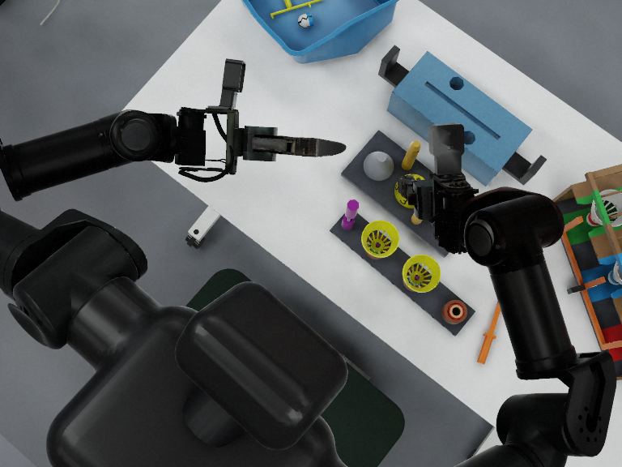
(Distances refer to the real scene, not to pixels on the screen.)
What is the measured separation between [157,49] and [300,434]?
6.177 feet

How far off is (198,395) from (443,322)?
0.702 meters

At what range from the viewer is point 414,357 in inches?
52.39

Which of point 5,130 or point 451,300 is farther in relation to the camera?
point 5,130

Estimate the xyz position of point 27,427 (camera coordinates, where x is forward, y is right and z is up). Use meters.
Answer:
(2.037, -0.791, -0.540)

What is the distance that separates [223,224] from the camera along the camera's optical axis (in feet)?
7.180

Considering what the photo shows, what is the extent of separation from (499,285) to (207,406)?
1.449ft

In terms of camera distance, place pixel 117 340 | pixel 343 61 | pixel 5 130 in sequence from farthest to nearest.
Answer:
1. pixel 5 130
2. pixel 343 61
3. pixel 117 340

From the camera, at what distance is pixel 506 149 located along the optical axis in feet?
4.361

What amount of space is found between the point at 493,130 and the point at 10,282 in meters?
0.878

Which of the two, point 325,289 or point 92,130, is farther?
point 325,289

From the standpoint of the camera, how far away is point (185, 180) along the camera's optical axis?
4.582 ft

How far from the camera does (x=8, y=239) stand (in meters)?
0.864

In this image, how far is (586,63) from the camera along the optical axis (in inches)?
92.30

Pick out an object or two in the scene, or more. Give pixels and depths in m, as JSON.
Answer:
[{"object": "yellow-green shuttlecock skirt", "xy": [432, 266], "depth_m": 1.285}, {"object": "orange-brown rod", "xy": [484, 353], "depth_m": 1.320}, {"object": "blue rectangular box", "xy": [487, 126], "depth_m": 1.339}]

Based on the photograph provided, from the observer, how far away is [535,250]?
0.953 metres

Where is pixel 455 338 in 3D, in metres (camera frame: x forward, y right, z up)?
(1.340, 0.265, -0.192)

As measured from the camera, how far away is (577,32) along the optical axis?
2370mm
